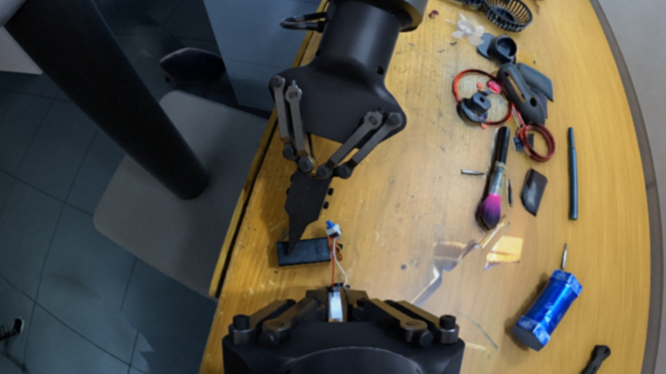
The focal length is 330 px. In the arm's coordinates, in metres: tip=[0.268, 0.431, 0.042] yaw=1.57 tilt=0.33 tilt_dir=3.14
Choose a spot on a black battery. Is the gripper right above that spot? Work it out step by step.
Black battery: pixel (310, 251)
Where the gripper would land: (332, 290)
Gap right in the image: about -0.017 m
Gap up in the image: about 0.028 m
Image right, in the arm's axes = (cos(yaw), sin(yaw)) = (cos(1.57), sin(1.57)) = (0.001, 1.000)
Image up, in the arm's axes = (-sin(yaw), cos(yaw)) = (-1.000, 0.001)
Move = gap right * image right + gap up * image up = -0.017 * (0.001, 1.000) + 0.028 * (-1.000, 0.001) = (-0.028, -0.017) m
Goal = tip + move = (0.268, 0.431) + (-0.028, -0.017) = (0.240, 0.414) m
Length of the move = sqrt((-0.028)^2 + (-0.017)^2) = 0.033 m
Lined up (within 0.02 m)? 0.033 >= 0.02, so no
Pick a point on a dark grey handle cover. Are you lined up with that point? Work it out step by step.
Dark grey handle cover: pixel (539, 117)
Where the gripper would land: (332, 290)
Gap right in the image: about 0.228 m
Gap up in the image: about 0.172 m
Image right, in the arm's axes = (cos(yaw), sin(yaw)) = (cos(1.57), sin(1.57)) = (0.001, 1.000)
Image up, in the arm's axes = (-sin(yaw), cos(yaw)) = (-1.000, 0.001)
Move = gap right * image right + gap up * image up = 0.228 * (0.001, 1.000) + 0.172 * (-1.000, 0.001) = (-0.172, 0.228) m
Goal = tip + move = (0.268, 0.431) + (-0.172, 0.228) = (0.096, 0.659) m
Length of the move = sqrt((-0.172)^2 + 0.228^2) = 0.286 m
Lined up (within 0.02 m)? 0.286 >= 0.02, so no
